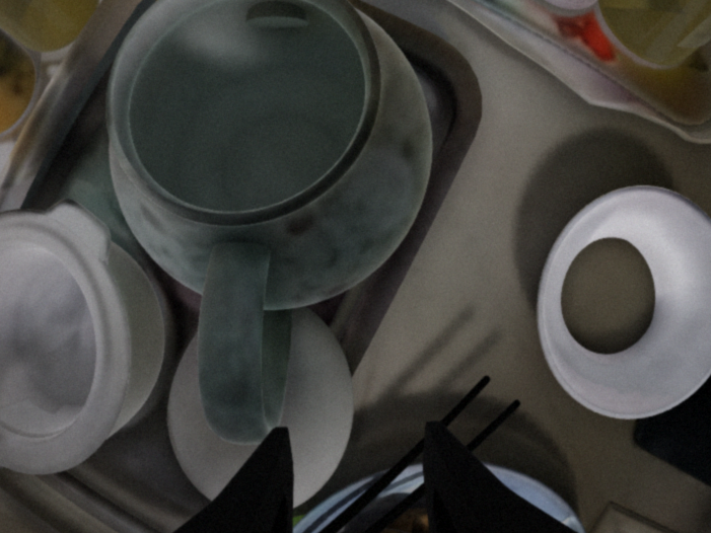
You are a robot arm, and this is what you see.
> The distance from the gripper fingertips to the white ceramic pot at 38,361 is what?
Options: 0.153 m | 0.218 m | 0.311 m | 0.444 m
0.218 m
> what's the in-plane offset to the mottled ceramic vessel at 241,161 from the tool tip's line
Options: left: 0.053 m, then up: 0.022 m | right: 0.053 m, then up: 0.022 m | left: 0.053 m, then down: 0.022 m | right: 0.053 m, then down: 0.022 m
left: 0.053 m, then up: 0.022 m
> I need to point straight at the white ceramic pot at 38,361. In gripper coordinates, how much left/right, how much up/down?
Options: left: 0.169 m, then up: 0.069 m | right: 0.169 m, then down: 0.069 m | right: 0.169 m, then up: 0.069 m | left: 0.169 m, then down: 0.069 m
left: 0.169 m, then down: 0.069 m
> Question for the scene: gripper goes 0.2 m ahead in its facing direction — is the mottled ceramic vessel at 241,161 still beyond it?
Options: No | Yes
No
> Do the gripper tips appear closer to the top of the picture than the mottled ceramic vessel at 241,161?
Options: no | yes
no
